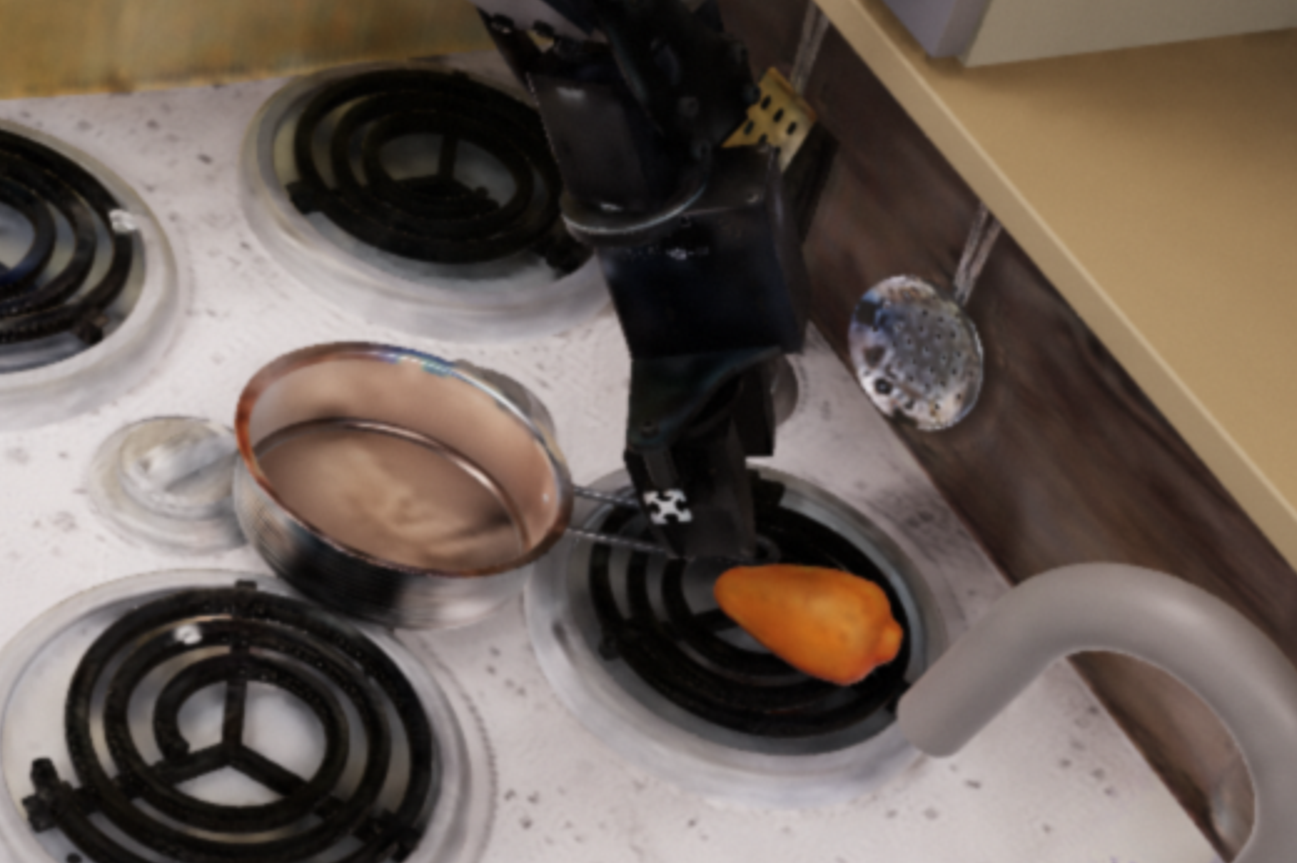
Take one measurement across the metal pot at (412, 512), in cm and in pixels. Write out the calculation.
True size ~ 10.2 cm
Edges: (235, 486), (585, 486)
Apparent size = 585 - 235 = 350 px
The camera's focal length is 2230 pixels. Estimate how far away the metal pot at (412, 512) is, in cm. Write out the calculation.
Distance from the camera = focal length * true size / apparent size = 2230 * 10.2 / 350 = 65.0 cm
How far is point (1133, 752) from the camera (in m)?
0.713
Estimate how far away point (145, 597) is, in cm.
61.2
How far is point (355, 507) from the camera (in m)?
0.656
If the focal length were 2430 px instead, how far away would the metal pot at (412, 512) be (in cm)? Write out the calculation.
Distance from the camera = focal length * true size / apparent size = 2430 * 10.2 / 350 = 70.8 cm
